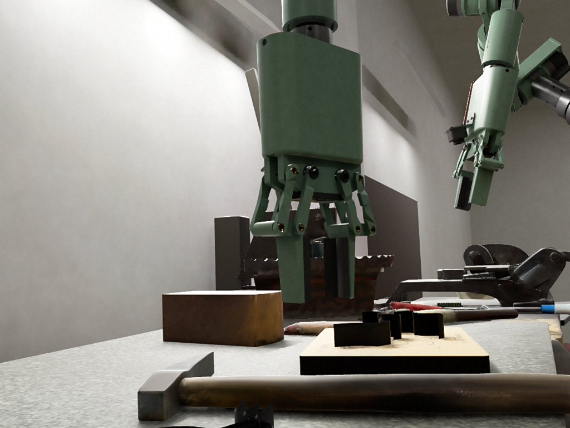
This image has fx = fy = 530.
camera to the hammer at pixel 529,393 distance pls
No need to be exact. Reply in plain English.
34 cm, roughly.

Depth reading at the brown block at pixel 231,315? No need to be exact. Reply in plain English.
68 cm or so.

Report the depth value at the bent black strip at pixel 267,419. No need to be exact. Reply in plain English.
It's roughly 29 cm from the lens.

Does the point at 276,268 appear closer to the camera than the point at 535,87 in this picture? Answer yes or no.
Yes

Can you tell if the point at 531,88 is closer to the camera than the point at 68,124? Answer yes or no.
No

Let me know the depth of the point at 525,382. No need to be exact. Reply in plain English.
Depth: 34 cm.

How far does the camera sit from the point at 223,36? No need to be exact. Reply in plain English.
I'd say 131 cm.

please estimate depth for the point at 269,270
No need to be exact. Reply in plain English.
About 84 cm.

